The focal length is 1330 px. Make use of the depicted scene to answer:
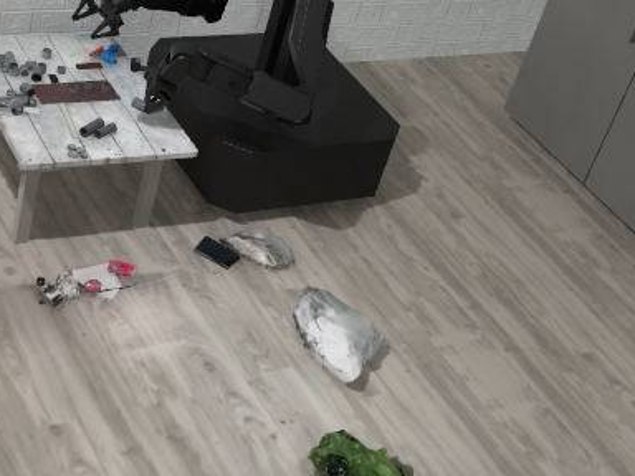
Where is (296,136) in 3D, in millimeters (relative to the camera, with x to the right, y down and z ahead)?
(-58, -286, 3722)

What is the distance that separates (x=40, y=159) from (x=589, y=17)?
1.91 metres

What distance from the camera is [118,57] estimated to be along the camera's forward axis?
3741 mm

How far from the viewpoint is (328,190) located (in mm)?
3851

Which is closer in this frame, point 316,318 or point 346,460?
point 346,460

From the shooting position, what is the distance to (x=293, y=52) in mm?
3443

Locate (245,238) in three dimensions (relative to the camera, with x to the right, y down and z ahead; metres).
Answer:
(-0.198, 0.002, 3.638)

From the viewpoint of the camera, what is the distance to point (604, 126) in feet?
13.95

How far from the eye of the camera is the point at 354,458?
3009mm

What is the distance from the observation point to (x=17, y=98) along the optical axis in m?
3.39

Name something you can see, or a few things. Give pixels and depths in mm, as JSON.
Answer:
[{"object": "large brown sheet", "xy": [60, 93], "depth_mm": 3506}, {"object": "black phone", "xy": [209, 247], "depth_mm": 3609}]

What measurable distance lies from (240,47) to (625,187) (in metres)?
1.29

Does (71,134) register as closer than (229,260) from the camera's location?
Yes

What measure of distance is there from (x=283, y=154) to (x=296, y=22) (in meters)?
0.41

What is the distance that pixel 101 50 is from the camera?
3.71 metres

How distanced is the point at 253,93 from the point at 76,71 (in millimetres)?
563

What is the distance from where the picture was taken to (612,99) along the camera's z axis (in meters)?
4.21

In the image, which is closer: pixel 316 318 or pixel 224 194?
pixel 316 318
